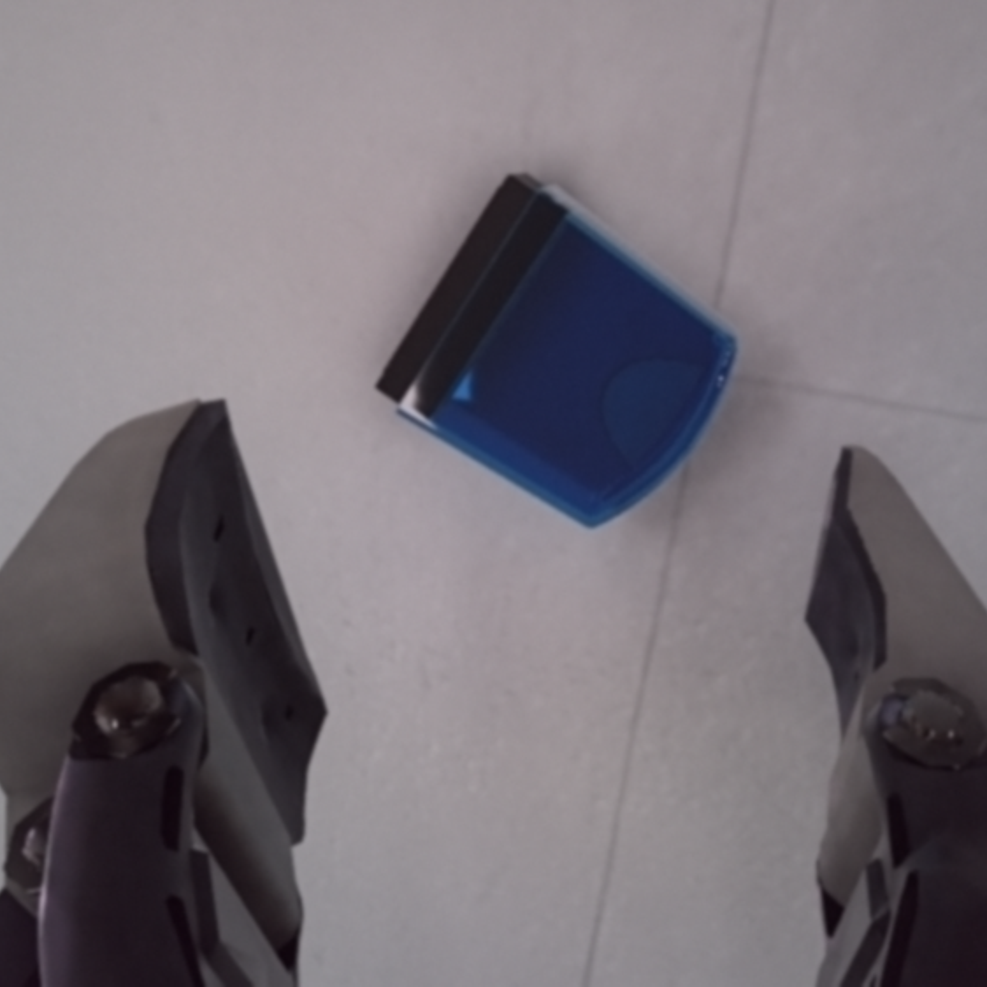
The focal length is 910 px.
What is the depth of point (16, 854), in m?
0.08
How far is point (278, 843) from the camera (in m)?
0.10
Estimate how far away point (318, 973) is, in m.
0.23
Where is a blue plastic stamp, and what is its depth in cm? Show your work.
Pixel: (536, 359)
Edge pixels: (441, 277), (700, 440)
Size in the image = √((700 − 441)² + (440 − 277)²) = 306 px
Actual size ≈ 5.4 cm
Distance from the camera = focal length × actual size ÷ size in the image = 910 × 5.4 ÷ 306 = 16.1 cm
